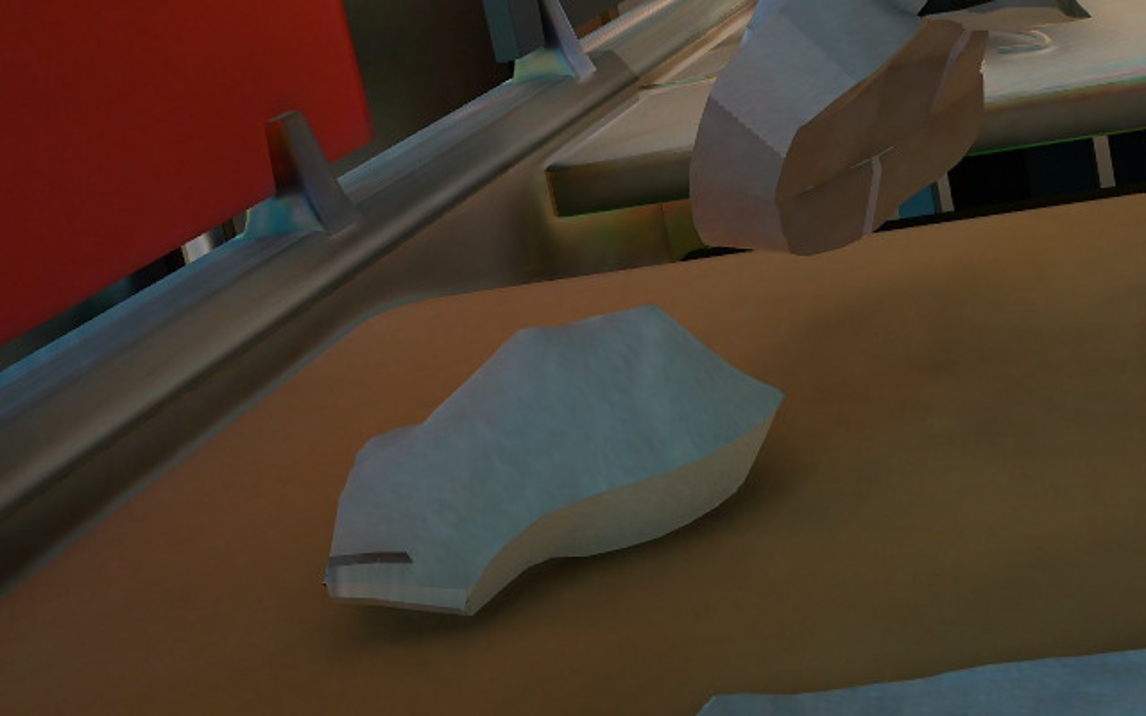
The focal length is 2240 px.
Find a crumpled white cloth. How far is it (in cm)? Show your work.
Position in the image: (686, 421)
Edge pixels: (333, 540), (739, 371)
Size in pixels = sqrt((739 - 333)**2 + (540 - 371)**2) = 440 px
Actual size ~ 16.6 cm
Depth = focal length * actual size / size in pixels = 2240 * 16.6 / 440 = 84.5 cm
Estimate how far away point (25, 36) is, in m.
1.108
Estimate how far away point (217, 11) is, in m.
1.303
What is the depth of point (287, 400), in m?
1.169
